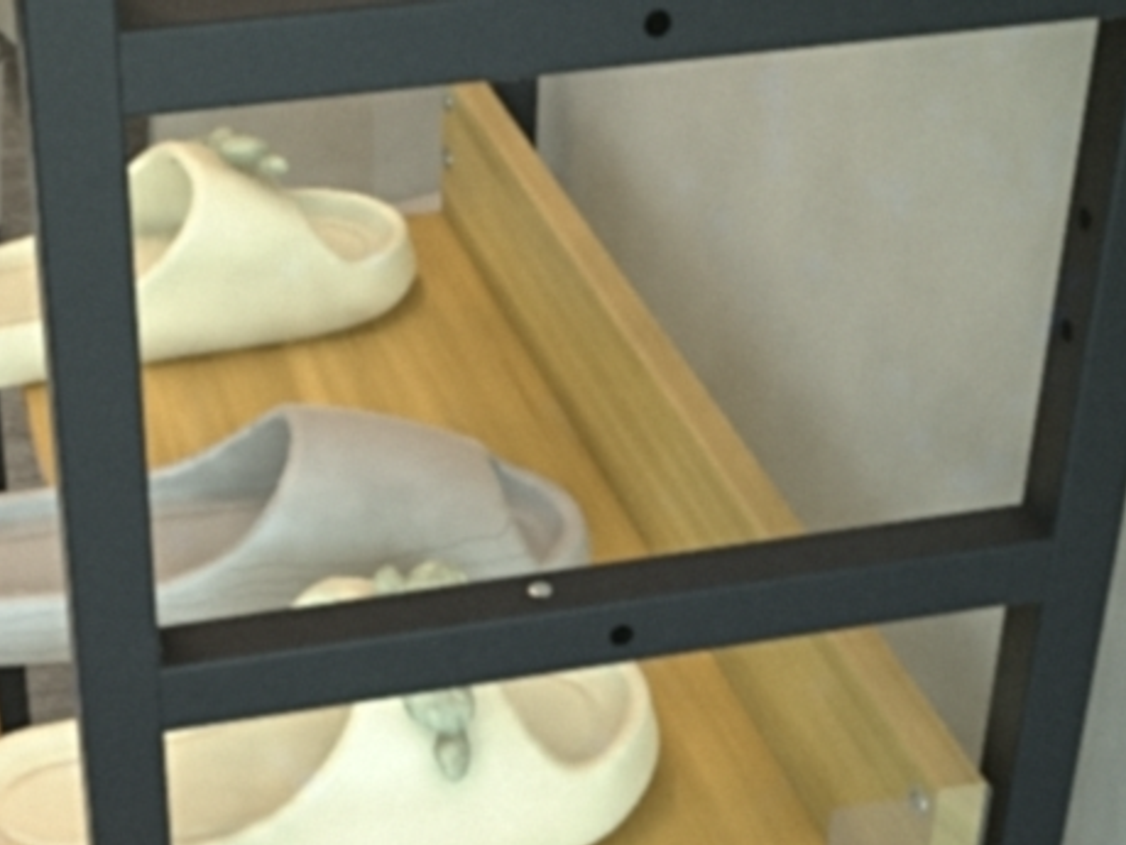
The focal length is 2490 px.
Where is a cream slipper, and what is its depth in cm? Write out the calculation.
Location: (294, 273)
Edge pixels: (252, 137), (283, 340)
Apparent size = √((283 - 252)² + (340 - 137)²) = 205 px
Physical size ≈ 9.4 cm
Depth = focal length · physical size / apparent size = 2490 · 9.4 / 205 = 114.2 cm
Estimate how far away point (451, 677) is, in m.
0.690
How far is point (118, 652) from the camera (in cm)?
65.9
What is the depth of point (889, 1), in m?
0.611
